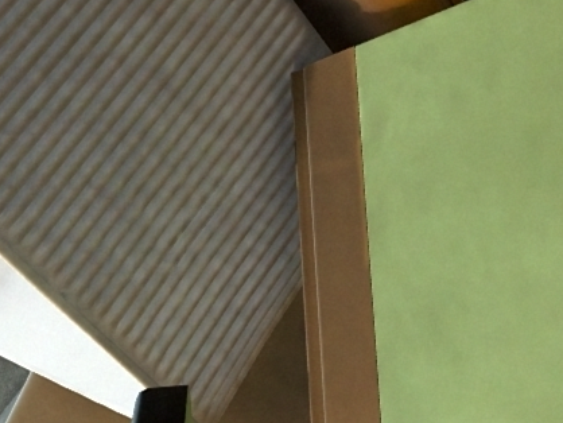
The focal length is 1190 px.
The range from the camera to pixel 540,117 is 376 millimetres.
Seen from the camera, of pixel 547,315 and pixel 276,37 the further one is pixel 276,37.
In camera coordinates, pixel 132,380 has a depth of 544 millimetres.
